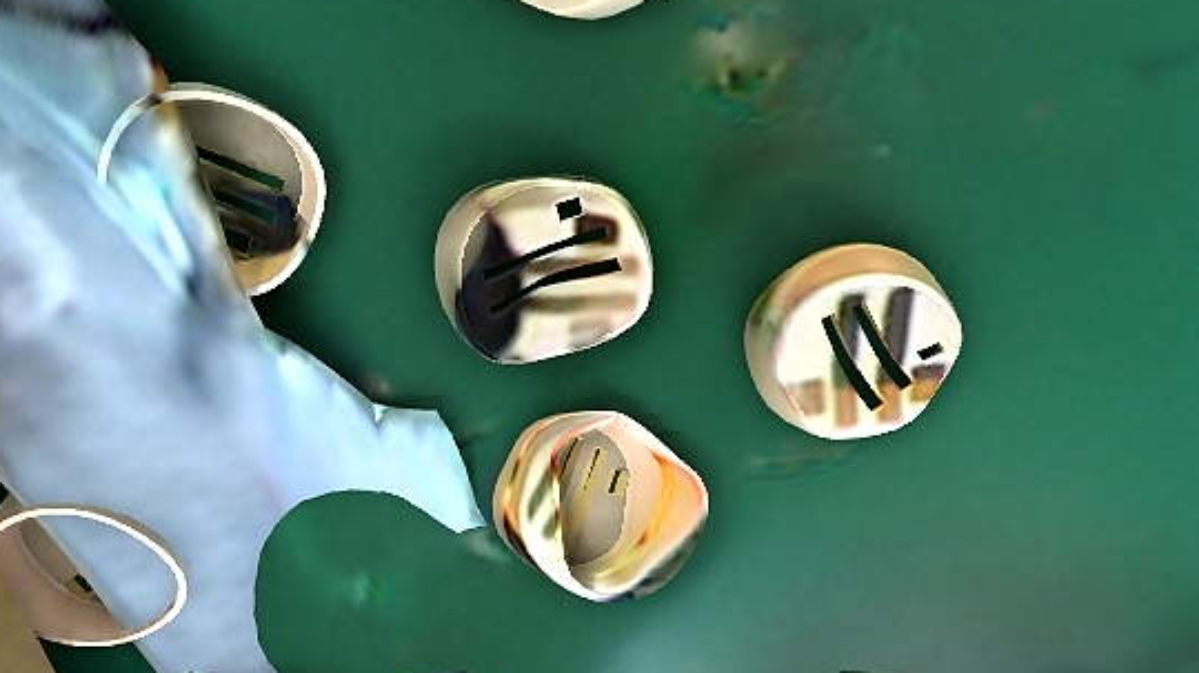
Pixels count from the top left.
Prompt: Across, is the cream container at pixel column 802, row 349 bigger than 0.095 meters?
Response: no

